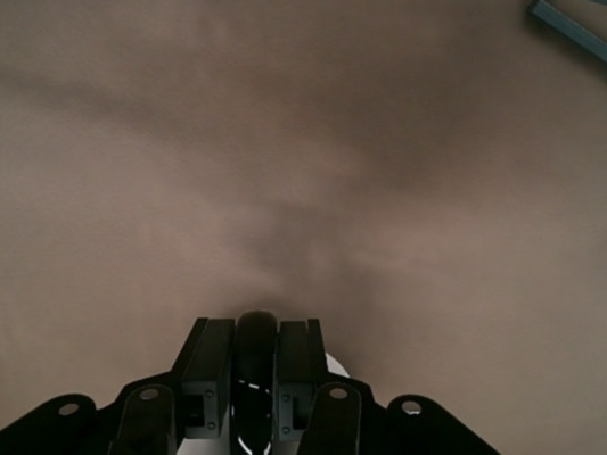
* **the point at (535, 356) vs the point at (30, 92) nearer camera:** point at (30, 92)
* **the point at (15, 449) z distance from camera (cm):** 9.0
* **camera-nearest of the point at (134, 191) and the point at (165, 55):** point at (165, 55)
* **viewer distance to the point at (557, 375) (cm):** 24.4
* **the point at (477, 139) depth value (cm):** 18.0
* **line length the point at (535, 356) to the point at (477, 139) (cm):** 13.3
